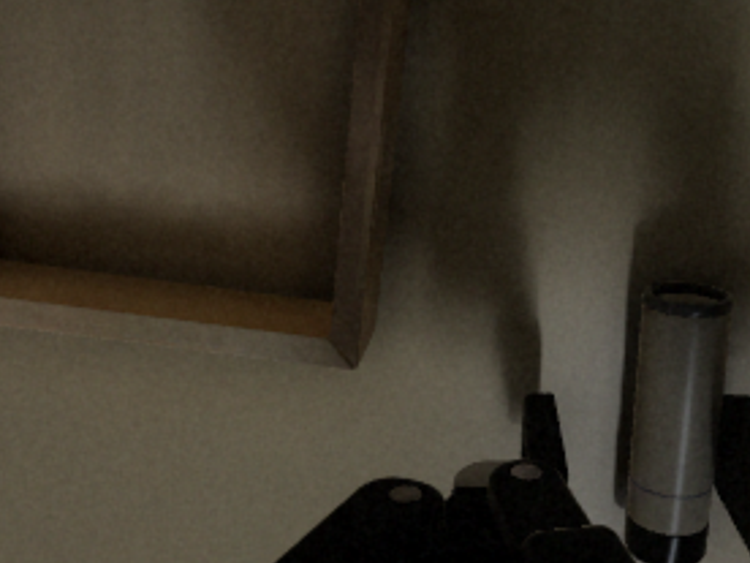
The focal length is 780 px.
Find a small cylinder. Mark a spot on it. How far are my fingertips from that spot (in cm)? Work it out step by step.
Where the fingertips would meet: pixel (633, 433), depth ≈ 16.9 cm
Small cylinder: pixel (667, 382), depth ≈ 15.7 cm
Ahead = object depth − fingertip depth = 15.7 − 16.9 = -1.2 cm
Right of the fingertips ≈ 0.5 cm
Down from the fingertips ≈ -1.2 cm
Total distance = √(ahead² + right² + down²) = √((-1.2)² + 0.5² + (-1.2)²) = 1.8 cm
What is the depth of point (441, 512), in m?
0.114
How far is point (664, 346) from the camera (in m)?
0.156
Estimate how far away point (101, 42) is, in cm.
15.5
